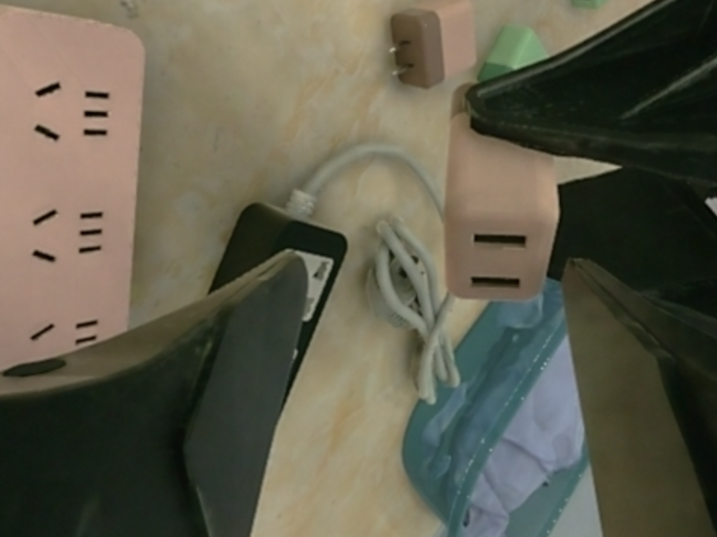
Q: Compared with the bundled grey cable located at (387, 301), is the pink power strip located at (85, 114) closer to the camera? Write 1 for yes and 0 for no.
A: 1
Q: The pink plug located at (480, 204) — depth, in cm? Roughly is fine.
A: roughly 12 centimetres
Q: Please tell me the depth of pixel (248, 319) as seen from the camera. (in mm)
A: roughly 116 millimetres
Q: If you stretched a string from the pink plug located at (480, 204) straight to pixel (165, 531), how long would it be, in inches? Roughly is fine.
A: roughly 3 inches
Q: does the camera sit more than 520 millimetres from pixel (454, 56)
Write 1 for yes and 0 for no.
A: 0
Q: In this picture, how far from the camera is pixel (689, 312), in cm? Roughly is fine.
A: roughly 15 centimetres
